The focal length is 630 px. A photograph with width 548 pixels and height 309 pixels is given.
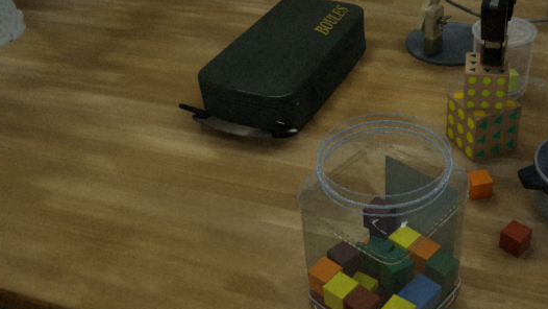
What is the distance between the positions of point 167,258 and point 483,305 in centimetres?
35.5

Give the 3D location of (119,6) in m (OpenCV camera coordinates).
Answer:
(-0.301, -0.292, 1.319)

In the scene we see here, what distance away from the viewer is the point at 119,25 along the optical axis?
4.101 feet

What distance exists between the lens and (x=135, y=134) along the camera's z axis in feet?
3.13

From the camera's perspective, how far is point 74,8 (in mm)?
1332

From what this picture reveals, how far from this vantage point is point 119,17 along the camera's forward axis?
50.38 inches

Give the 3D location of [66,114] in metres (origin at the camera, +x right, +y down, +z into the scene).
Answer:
(-0.308, -0.061, 1.020)

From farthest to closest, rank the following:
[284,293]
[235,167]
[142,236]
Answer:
[235,167] → [142,236] → [284,293]

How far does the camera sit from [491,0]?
65.4 centimetres

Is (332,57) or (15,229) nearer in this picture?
(15,229)

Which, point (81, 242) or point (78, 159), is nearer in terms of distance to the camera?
point (81, 242)

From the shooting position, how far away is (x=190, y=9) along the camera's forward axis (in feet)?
4.18

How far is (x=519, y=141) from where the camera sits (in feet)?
2.71

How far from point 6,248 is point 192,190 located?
217 mm

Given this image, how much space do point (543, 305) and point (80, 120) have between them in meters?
0.71

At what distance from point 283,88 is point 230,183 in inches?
5.81

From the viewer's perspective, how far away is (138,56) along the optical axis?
1142 millimetres
